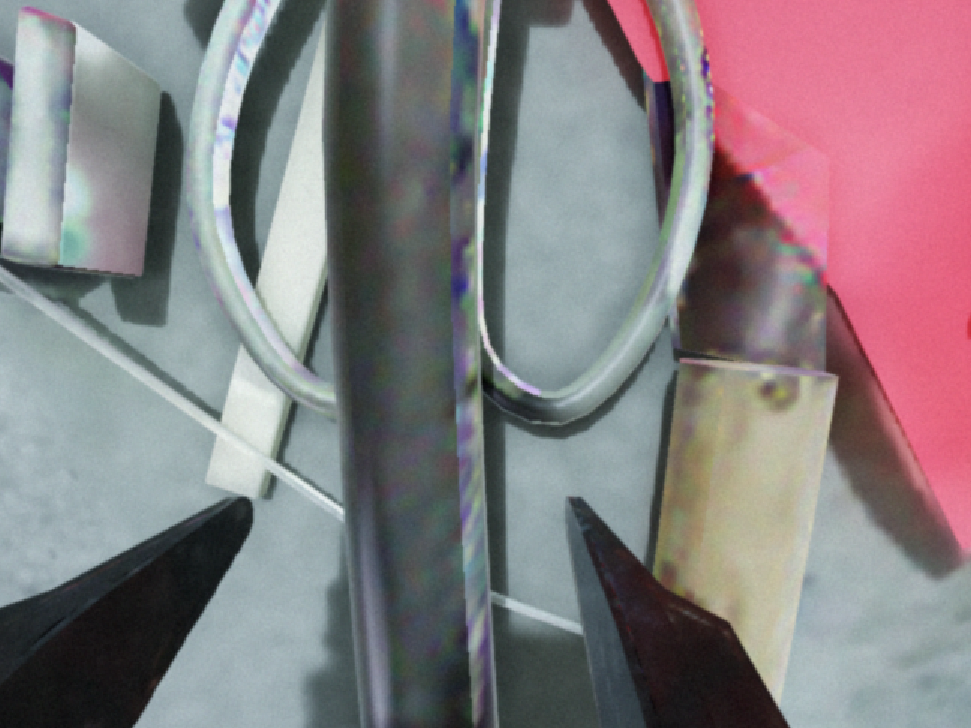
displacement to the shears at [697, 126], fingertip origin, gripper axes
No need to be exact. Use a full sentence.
In the end effector's own frame, reaching the shears at [697, 126] takes a move of 6 cm to the right, 7 cm up and 3 cm forward.
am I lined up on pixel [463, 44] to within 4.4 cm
no
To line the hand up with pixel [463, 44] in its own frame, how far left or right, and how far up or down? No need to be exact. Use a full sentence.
The in-plane displacement from the gripper axis to pixel [463, 44] amounts to 1 cm to the right and 8 cm up.
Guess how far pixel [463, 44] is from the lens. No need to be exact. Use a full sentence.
Relative to the camera, pixel [463, 44] sits at a depth of 7 cm.
